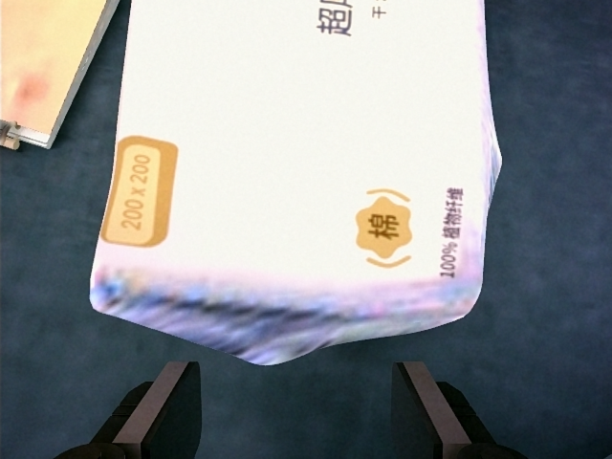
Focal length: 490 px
### dist the point at (249, 207) to the point at (126, 316)?
A) 84 mm B) 182 mm C) 393 mm D) 39 mm
D

### Please estimate how far the point at (176, 26) lies from the point at (159, 436).
A) 98 mm B) 46 mm
A

### Estimate the camera's range to the point at (126, 316).
A) 176 mm B) 116 mm C) 403 mm D) 266 mm
B

### Does the point at (159, 436) appear deeper in the image than the point at (416, 198)?
A) Yes B) No
B

